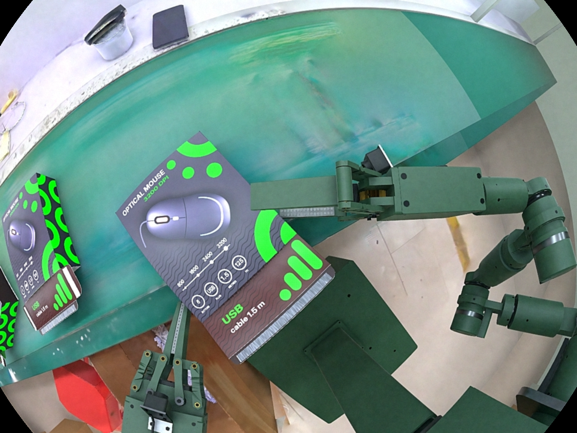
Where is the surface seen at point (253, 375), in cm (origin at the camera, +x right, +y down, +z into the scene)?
(-13.4, 61.0, 73.1)

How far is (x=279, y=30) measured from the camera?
0.368 m

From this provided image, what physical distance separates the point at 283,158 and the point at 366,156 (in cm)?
15.4

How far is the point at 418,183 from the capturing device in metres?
0.170

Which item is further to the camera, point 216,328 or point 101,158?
point 101,158

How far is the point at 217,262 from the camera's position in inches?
9.81

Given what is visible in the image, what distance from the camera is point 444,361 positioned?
1.176m

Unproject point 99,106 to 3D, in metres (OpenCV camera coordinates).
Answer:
(-0.361, -0.210, 0.302)

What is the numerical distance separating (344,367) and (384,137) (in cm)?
59.5

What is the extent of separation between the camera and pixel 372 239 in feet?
3.826

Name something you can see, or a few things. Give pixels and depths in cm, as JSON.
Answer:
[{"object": "dark rectangular slab", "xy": [172, 17], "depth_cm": 32.4}]

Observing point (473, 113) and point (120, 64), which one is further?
point (473, 113)

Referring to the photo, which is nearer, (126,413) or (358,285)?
(126,413)

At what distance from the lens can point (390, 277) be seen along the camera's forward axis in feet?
3.815

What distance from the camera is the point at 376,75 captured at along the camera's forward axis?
38.8 cm

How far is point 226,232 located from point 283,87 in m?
0.265

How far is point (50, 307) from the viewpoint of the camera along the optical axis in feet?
0.689

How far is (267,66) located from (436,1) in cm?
90.4
